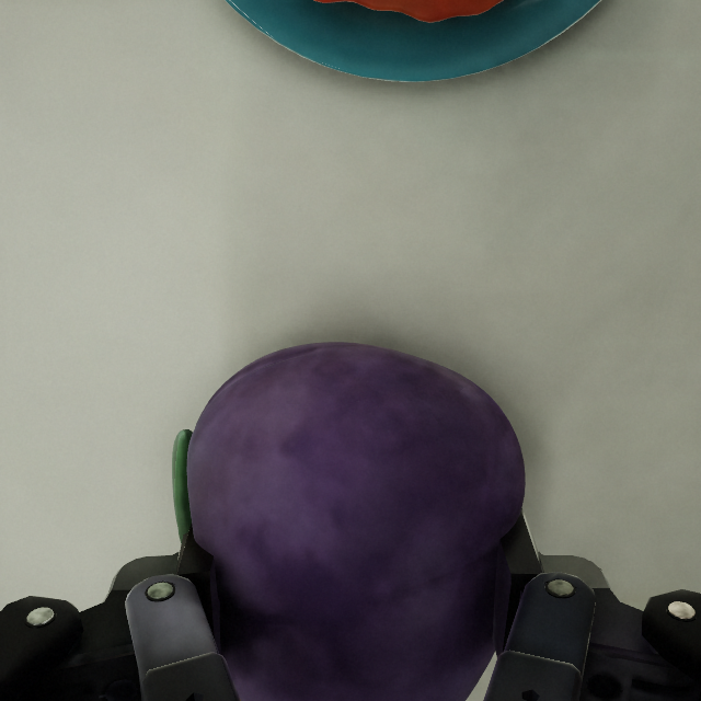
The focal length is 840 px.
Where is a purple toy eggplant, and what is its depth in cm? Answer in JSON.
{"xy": [378, 549], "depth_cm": 14.3}
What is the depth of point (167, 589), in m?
0.140
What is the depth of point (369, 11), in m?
0.160
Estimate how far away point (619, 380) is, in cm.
19.9
